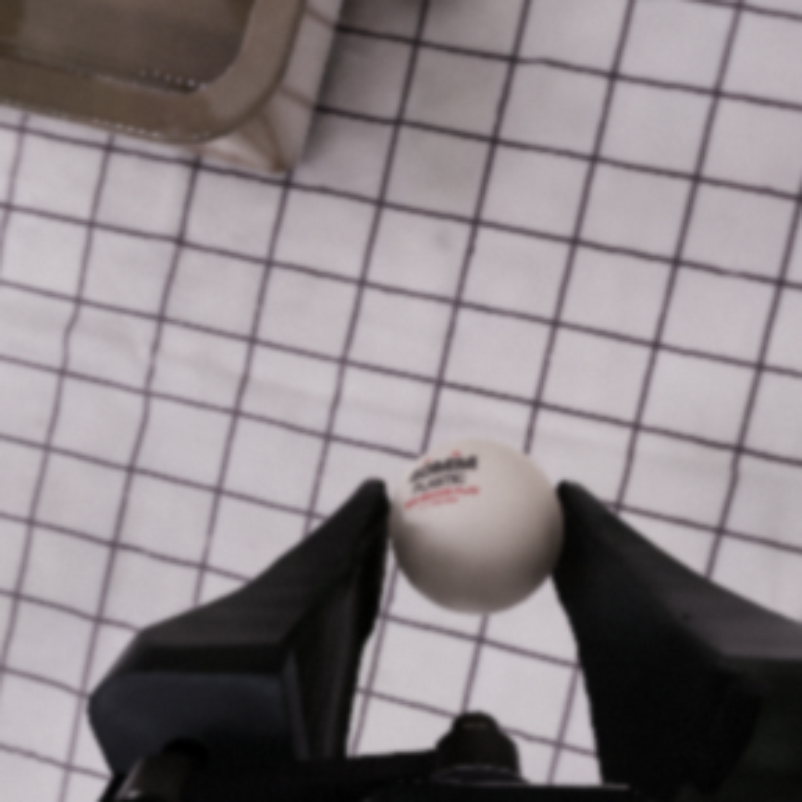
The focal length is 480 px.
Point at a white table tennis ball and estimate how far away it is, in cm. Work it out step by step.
Position in the image: (456, 517)
Edges: (475, 439), (475, 616)
Apparent size = 616 - 439 = 177 px
Physical size ~ 3.7 cm
Distance from the camera = focal length * physical size / apparent size = 480 * 3.7 / 177 = 10.0 cm
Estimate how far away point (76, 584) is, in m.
0.249
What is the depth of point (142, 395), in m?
0.245
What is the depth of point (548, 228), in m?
0.230
